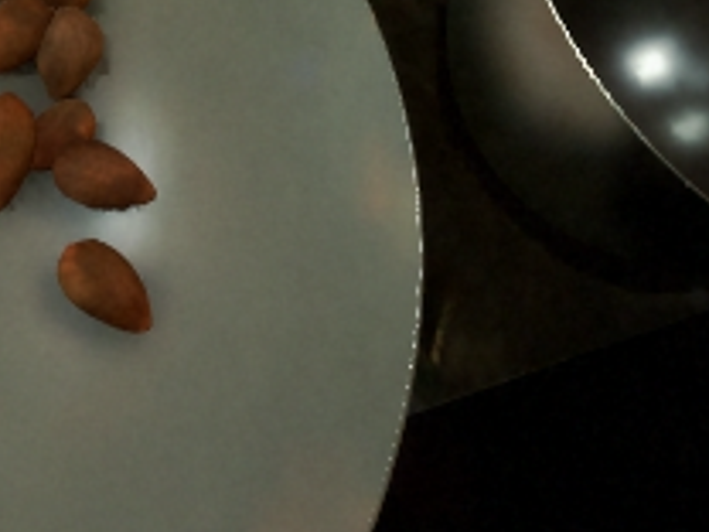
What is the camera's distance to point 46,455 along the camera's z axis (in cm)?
12.0

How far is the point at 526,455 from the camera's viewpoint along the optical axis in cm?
18.7

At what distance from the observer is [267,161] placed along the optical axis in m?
0.159

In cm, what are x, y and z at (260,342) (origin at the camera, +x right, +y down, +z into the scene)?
(-1.7, 1.3, 14.3)

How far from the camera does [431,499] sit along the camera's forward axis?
6.64 inches

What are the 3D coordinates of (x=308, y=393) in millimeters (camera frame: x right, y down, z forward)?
(-9, 21, 140)

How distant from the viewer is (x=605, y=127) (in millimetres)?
153

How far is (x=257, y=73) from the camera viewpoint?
16.5 cm

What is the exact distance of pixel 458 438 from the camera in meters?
0.178

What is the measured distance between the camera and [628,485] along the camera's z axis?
0.665ft

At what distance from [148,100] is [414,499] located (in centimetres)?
9.5

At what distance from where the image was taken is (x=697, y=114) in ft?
0.800

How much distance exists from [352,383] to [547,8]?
0.080m

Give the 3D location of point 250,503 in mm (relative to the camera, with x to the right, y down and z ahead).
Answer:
(-17, 36, 129)
